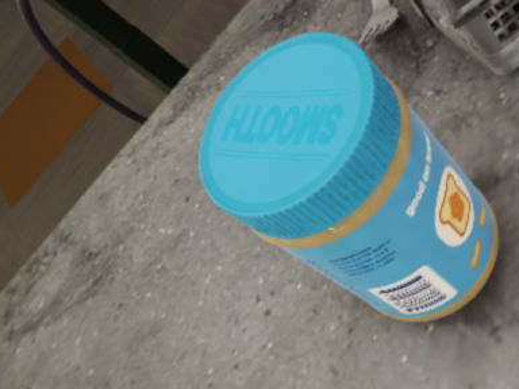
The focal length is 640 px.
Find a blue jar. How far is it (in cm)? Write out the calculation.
Pixel: (452, 243)
Opposite edges: (342, 286), (454, 159)
Apparent size = √((454 - 342)² + (286 - 159)²) = 169 px
Actual size ≈ 6.6 cm
Depth = focal length · actual size / apparent size = 640 · 6.6 / 169 = 25.0 cm
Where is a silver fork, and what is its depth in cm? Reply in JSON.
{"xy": [379, 22], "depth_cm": 38.8}
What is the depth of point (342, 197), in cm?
20.1
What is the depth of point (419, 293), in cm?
26.2
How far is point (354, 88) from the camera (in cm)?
20.5
